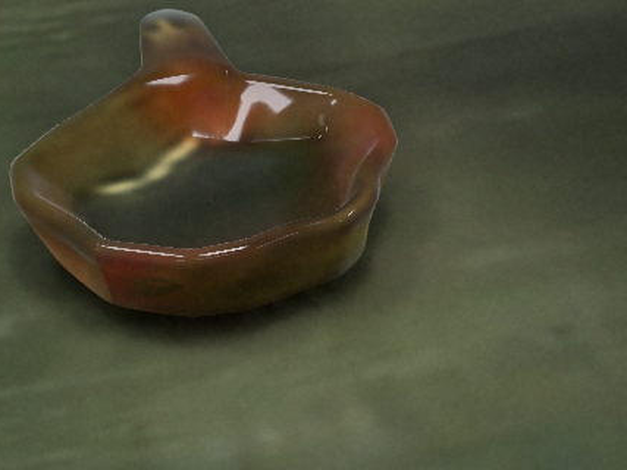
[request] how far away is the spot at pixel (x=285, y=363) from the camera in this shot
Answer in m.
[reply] About 0.501 m.
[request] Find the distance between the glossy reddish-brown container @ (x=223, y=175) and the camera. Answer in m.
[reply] About 0.537 m.
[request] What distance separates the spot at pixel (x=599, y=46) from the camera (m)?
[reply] About 0.599 m.
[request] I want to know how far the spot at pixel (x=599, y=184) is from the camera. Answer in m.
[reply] About 0.548 m.
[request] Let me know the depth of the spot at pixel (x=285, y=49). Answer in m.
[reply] About 0.608 m.
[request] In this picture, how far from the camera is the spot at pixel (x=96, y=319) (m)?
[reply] About 0.518 m.
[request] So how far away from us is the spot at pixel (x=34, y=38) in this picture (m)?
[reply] About 0.621 m.
